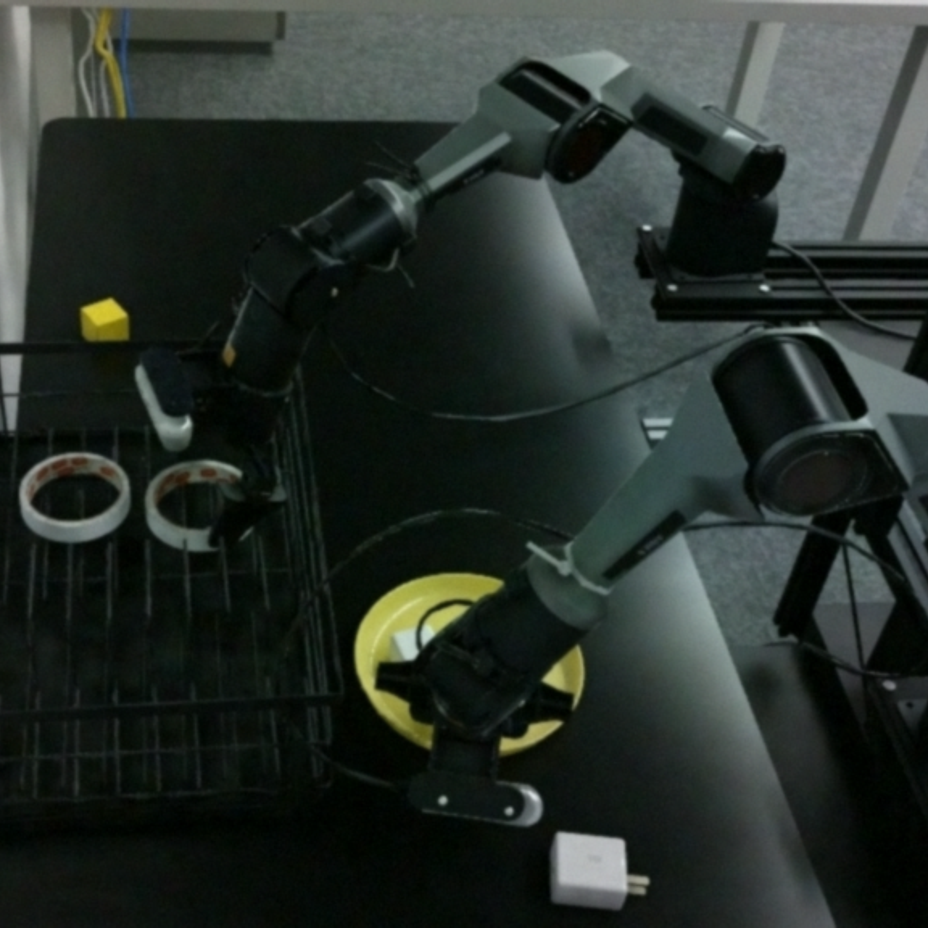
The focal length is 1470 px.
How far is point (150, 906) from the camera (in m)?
1.015
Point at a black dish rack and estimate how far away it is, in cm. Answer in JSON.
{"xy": [65, 656], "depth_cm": 115.8}
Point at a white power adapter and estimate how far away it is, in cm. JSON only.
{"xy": [603, 883], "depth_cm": 102.6}
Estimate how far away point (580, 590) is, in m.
0.853
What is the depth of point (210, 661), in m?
1.165
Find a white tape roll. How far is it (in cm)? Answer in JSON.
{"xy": [208, 469], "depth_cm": 125.1}
